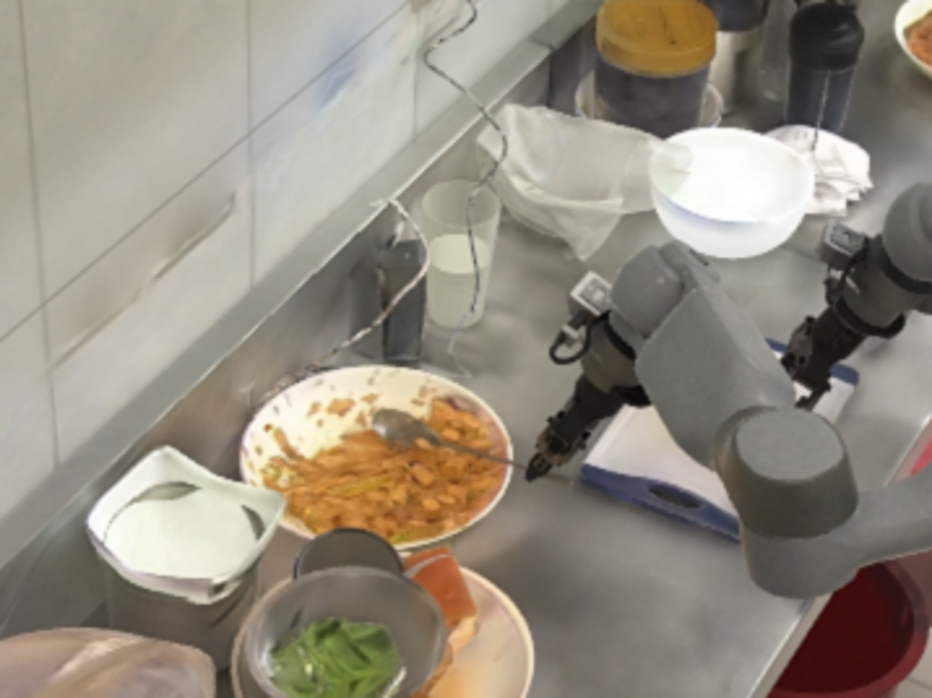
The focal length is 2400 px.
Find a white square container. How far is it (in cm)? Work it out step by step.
Position in the image: (152, 537)
Edge pixels: (101, 495), (257, 558)
Apparent size = sqrt((257 - 101)^2 + (558 - 495)^2) = 168 px
Real size ≈ 15.6 cm
Distance from the camera = focal length * real size / apparent size = 2400 * 15.6 / 168 = 222.9 cm
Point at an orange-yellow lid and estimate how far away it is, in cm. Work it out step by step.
Position in the image: (626, 27)
Edge pixels: (596, 31), (718, 31)
Apparent size = 718 - 596 = 122 px
Real size ≈ 14.1 cm
Distance from the camera = focal length * real size / apparent size = 2400 * 14.1 / 122 = 277.4 cm
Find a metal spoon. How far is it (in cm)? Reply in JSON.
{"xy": [399, 428], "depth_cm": 238.1}
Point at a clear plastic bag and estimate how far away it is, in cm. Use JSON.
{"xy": [652, 173], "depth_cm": 266.3}
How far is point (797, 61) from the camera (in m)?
2.851
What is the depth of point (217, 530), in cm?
217.0
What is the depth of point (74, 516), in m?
2.105
